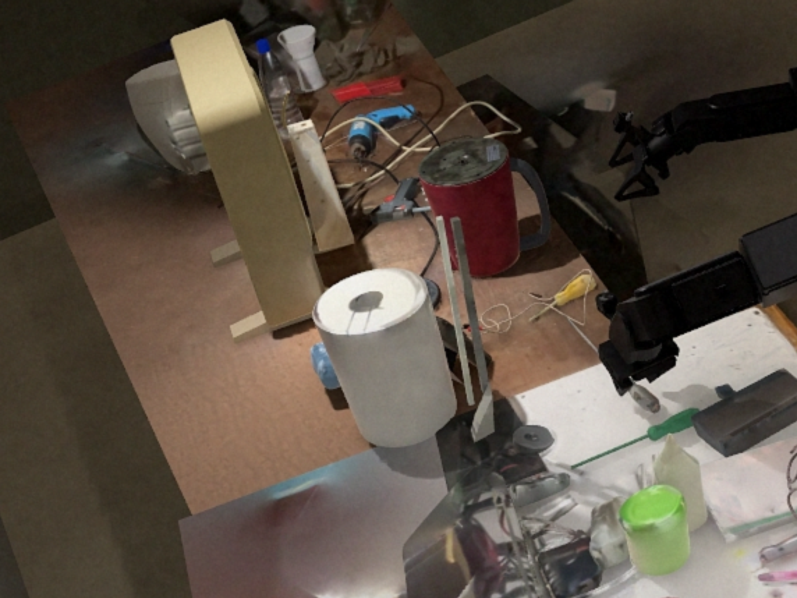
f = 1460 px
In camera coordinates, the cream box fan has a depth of 2.5 m.
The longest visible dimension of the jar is 0.1 m.
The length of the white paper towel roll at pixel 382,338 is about 0.3 m.
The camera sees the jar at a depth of 1.8 m.
